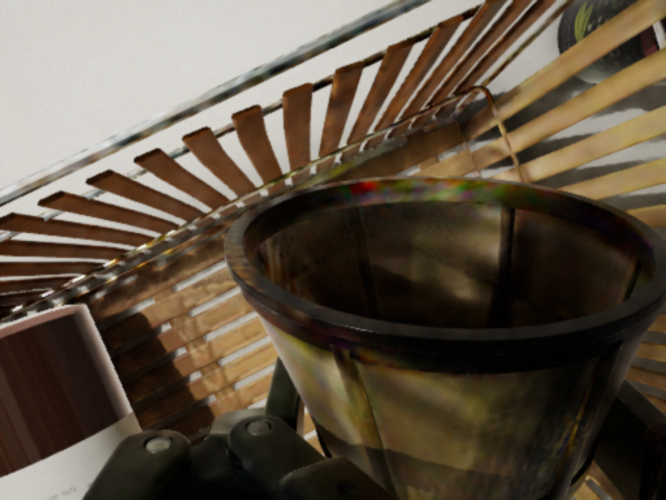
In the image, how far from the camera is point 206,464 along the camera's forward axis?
0.374 ft

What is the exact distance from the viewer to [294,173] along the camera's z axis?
232 millimetres

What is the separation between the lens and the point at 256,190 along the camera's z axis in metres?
0.232

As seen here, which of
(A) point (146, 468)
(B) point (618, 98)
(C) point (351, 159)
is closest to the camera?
(A) point (146, 468)

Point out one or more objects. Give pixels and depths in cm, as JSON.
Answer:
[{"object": "slatted basket", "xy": [579, 54], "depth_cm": 19.8}]

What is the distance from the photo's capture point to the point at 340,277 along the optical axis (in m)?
0.167

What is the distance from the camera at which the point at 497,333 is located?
91 millimetres

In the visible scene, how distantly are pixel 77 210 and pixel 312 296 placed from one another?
0.072 meters

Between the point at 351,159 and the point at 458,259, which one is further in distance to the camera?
the point at 351,159

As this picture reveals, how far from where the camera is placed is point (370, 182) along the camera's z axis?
0.167 meters

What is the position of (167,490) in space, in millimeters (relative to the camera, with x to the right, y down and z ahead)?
(-29, 42, 105)

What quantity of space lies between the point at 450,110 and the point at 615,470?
0.157 metres

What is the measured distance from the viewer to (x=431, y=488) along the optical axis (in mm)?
117

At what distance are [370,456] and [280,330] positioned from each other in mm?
30

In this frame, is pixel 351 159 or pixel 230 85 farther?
pixel 351 159

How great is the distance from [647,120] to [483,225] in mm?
69

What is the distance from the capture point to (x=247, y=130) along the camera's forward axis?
169 mm

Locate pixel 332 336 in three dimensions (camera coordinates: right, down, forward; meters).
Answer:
(0.000, 0.014, 0.095)
